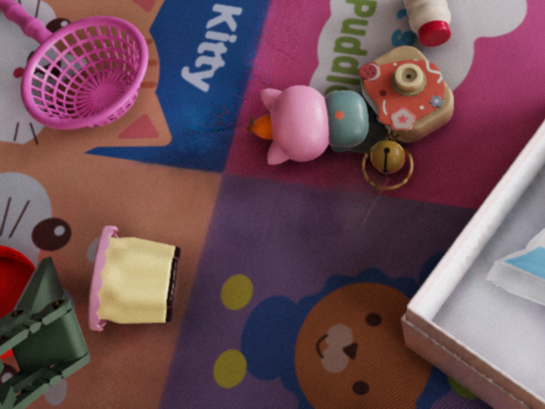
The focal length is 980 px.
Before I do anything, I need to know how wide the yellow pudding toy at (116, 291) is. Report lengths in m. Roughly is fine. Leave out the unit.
0.05
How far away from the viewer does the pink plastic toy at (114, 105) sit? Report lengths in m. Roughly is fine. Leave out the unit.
0.58
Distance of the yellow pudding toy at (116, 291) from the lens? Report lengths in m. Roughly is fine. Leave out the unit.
0.52
